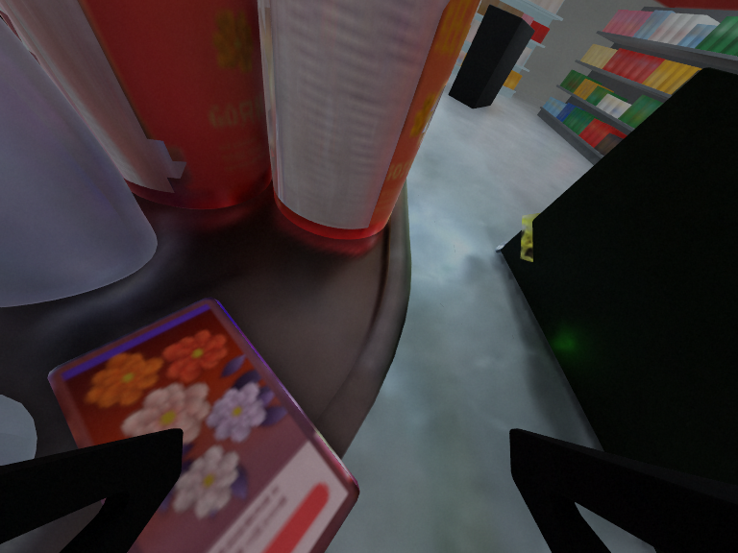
Checking: how far is the point at (17,135) from my camera right now?
A. 8.3 cm
B. 34.9 cm
C. 17.0 cm
Answer: A
Range to the point at (237,68)?
A. 13.1 cm
B. 28.1 cm
C. 2.9 cm
D. 6.1 cm
Answer: A
Estimate depth: the point at (416,144).
A. 9.8 cm
B. 15.8 cm
Answer: B
If I'm looking through this camera, how far away is the point at (35,258)?
A. 3.7 cm
B. 6.1 cm
C. 10.0 cm
D. 16.3 cm
Answer: C
What's the camera depth reading for the point at (159,370)?
A. 11.1 cm
B. 6.6 cm
C. 18.5 cm
Answer: A
